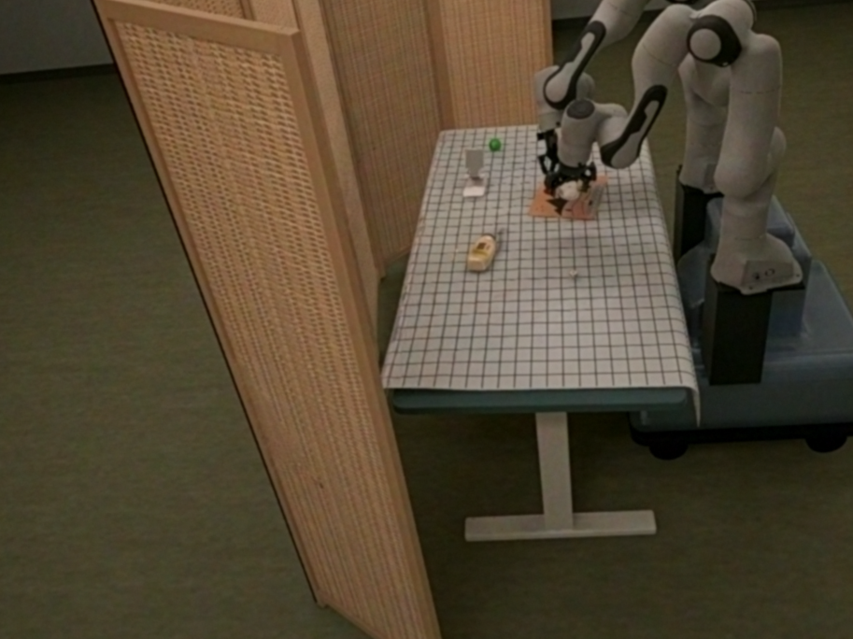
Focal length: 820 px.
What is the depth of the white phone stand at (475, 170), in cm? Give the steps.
Physical span ≈ 15.6 cm
Endpoints: (474, 196), (476, 148)
Span in pixels = √((476 − 474)² + (196 − 148)²) = 48 px
Depth = focal length × physical span / span in pixels = 820 × 15.6 / 48 = 266.5 cm
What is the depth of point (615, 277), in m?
2.20
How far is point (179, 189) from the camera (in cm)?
153.4
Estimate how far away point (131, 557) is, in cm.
253.9
